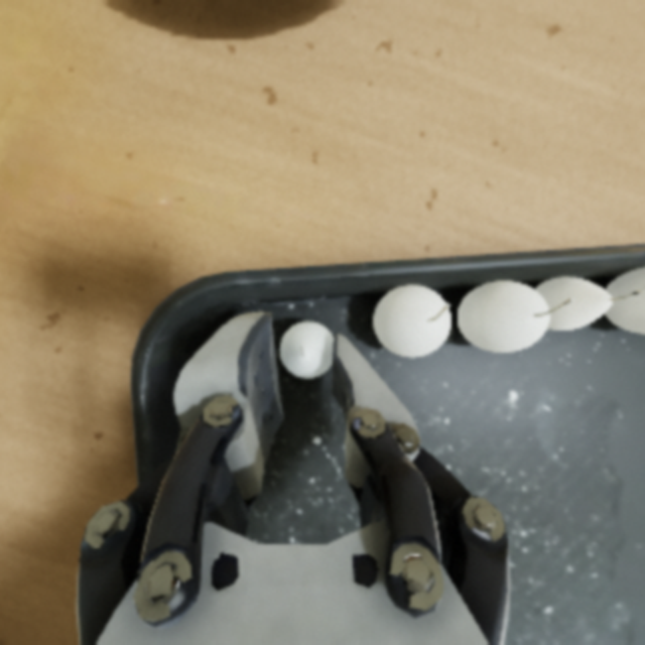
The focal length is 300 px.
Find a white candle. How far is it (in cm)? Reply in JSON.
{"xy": [422, 331], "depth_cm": 11.3}
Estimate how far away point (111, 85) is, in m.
0.15
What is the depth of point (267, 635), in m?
0.05
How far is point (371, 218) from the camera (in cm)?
15.5
